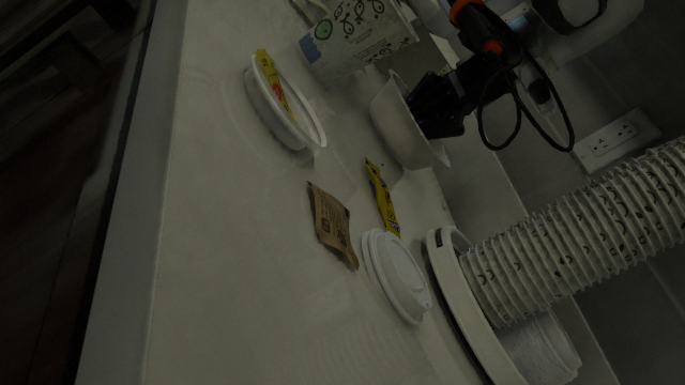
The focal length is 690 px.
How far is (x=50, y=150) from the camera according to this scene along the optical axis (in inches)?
22.44

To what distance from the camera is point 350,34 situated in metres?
0.714

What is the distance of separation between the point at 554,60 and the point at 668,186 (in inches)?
10.39

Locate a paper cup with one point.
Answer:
(358, 45)

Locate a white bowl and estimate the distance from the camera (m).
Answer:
[385, 108], 0.879 m

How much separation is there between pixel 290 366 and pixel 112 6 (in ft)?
1.498

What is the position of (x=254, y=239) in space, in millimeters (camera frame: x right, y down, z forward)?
(-50, 26, 387)

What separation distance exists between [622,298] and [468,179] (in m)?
0.341

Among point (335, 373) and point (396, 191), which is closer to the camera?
point (335, 373)

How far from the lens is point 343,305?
0.454m

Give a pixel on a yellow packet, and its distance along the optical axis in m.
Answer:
(384, 205), 0.683 m

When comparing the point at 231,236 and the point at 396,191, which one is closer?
the point at 231,236

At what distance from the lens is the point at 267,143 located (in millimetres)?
494

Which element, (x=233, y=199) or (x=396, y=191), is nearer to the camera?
(x=233, y=199)

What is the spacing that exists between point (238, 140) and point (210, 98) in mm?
32

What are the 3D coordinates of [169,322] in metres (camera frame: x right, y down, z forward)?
(-0.069, 0.052, 0.275)

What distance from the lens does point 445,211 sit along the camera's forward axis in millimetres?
1055

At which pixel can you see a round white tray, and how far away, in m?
(476,339), 0.667 m

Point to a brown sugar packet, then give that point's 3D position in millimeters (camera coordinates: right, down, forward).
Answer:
(330,230), at (-9, 27, 492)

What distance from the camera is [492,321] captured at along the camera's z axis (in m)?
0.695

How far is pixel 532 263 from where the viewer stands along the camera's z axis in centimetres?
67.5

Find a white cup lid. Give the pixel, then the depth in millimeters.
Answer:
(386, 253), 547 millimeters

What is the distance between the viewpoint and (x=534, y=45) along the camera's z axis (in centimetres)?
84.2
